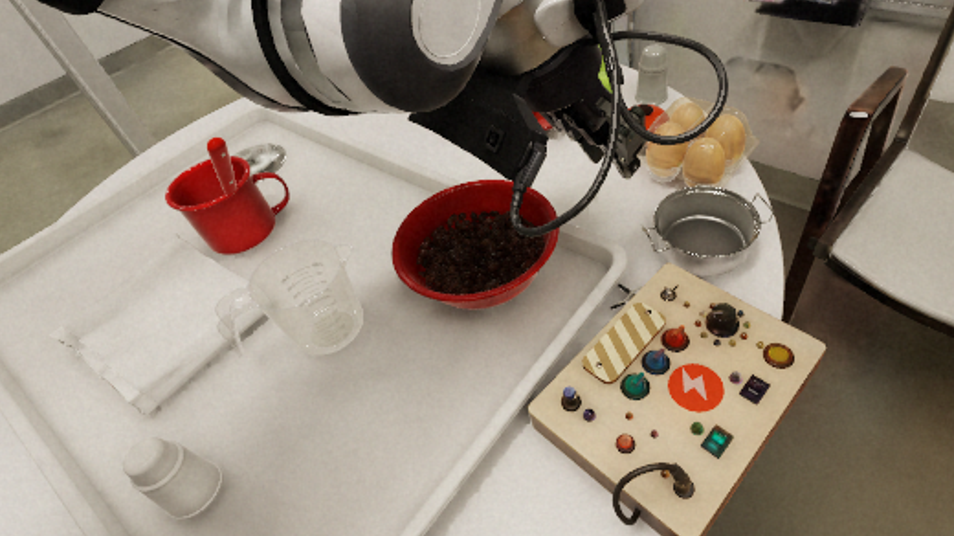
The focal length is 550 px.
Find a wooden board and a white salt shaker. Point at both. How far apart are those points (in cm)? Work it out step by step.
Wooden board: at (729, 397), depth ≈ 41.9 cm
White salt shaker: at (186, 472), depth ≈ 41.5 cm
Gap in the image plane ≈ 41.2 cm
Depth gap = 41.9 - 41.5 = 0.4 cm
Straight-line distance = √(gap in the image plane² + depth gap²) = √(41.2² + 0.4²) = 41.2 cm
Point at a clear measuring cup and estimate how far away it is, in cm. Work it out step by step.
Position in the image: (316, 272)
Opposite edges: (285, 246), (290, 339)
Size in pixels = √((290 - 285)² + (339 - 246)²) = 93 px
True size ≈ 8.6 cm
Distance = focal length · true size / size in pixels = 550 · 8.6 / 93 = 50.9 cm
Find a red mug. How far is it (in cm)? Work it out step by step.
Position in the image: (246, 208)
Opposite edges: (196, 163), (267, 234)
Size in pixels = √((267 - 196)² + (234 - 163)²) = 100 px
True size ≈ 11.3 cm
Distance = focal length · true size / size in pixels = 550 · 11.3 / 100 = 62.1 cm
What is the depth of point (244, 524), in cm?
42.5
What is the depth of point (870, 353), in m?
1.255
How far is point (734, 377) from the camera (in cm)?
42.3
